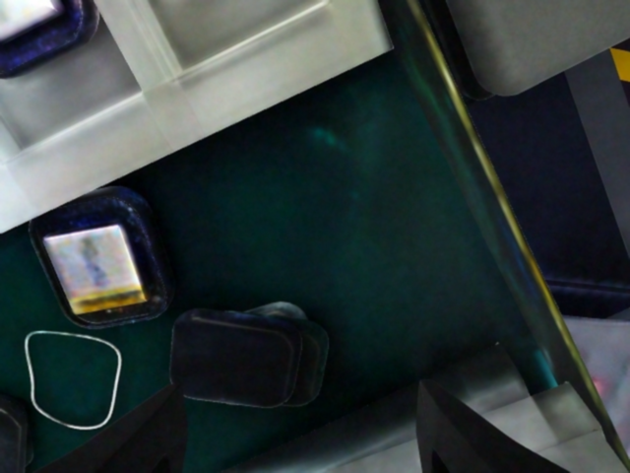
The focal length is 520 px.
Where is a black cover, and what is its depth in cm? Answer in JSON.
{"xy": [224, 348], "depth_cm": 18.2}
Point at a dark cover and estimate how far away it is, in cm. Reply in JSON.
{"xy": [312, 334], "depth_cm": 18.6}
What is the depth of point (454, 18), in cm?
63.3
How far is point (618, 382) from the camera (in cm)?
79.7
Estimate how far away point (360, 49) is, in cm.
13.7
